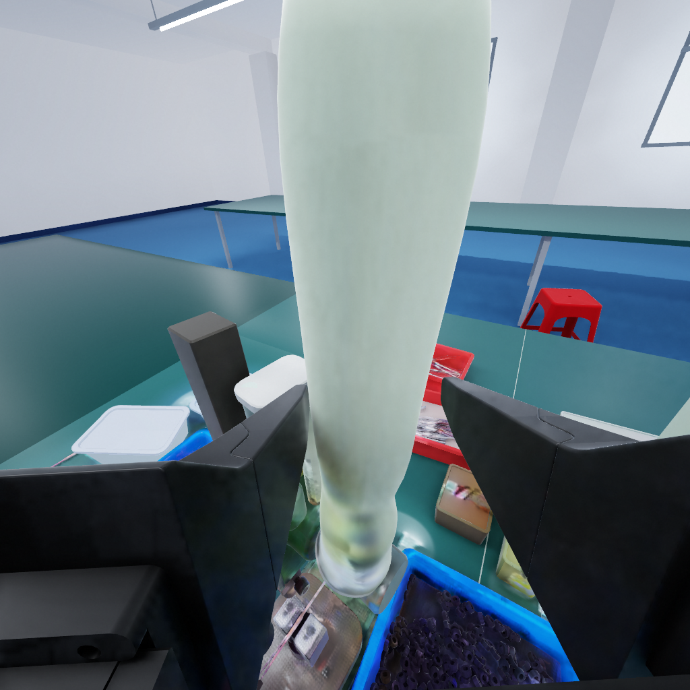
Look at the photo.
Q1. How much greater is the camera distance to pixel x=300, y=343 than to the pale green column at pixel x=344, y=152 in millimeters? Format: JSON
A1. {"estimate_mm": 897}

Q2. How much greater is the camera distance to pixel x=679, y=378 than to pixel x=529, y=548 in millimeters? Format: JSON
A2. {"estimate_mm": 666}

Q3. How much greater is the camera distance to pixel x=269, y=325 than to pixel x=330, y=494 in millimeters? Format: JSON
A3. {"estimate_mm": 934}

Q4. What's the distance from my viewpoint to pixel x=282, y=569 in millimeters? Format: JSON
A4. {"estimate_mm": 204}

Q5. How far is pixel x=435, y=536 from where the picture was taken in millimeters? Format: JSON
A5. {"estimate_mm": 456}

